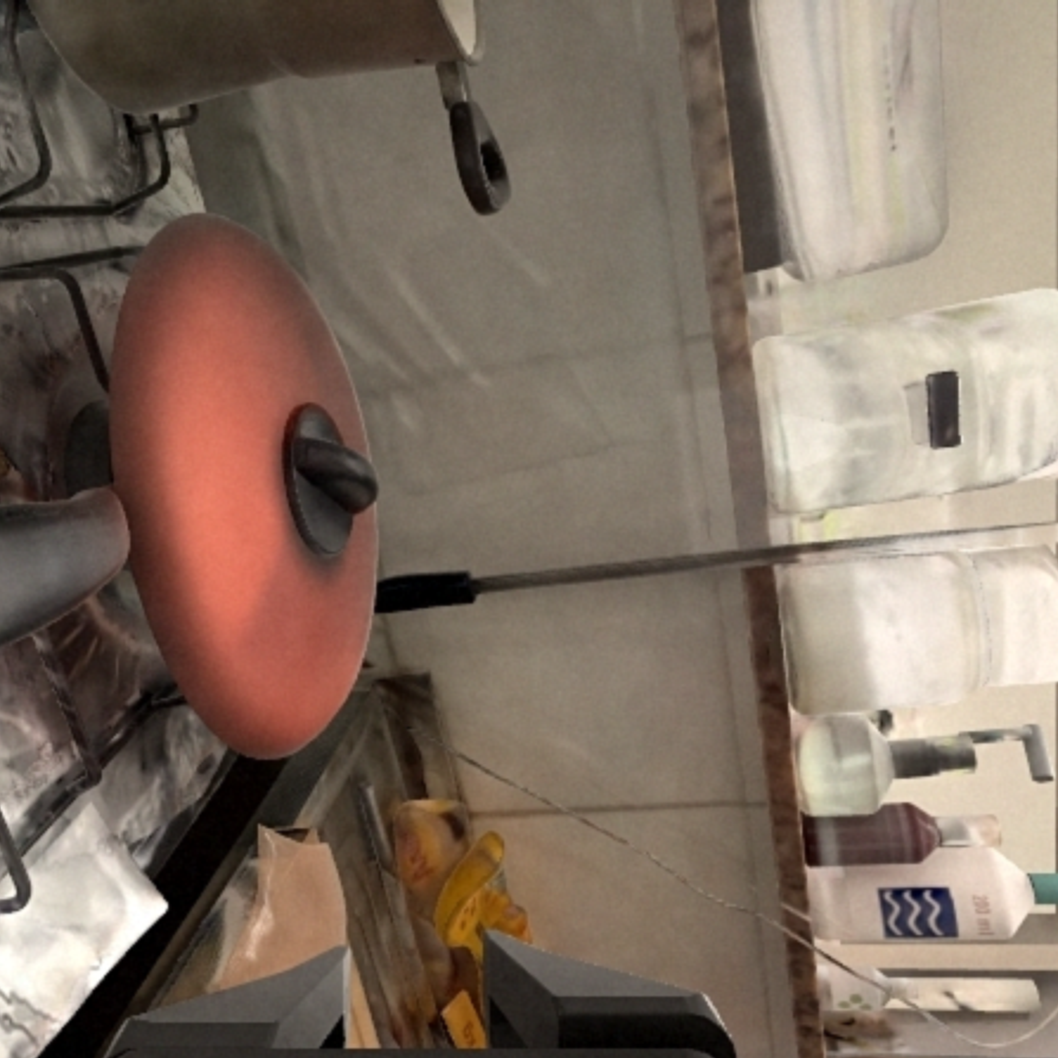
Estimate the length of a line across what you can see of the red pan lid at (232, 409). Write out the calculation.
Physical span ~ 21.2 cm
Opposite edges: (194, 213), (298, 749)
Apparent span = sqrt((298 - 194)**2 + (749 - 213)**2) = 546 px
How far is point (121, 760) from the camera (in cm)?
39.3
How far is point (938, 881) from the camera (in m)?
0.623
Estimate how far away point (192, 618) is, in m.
0.313
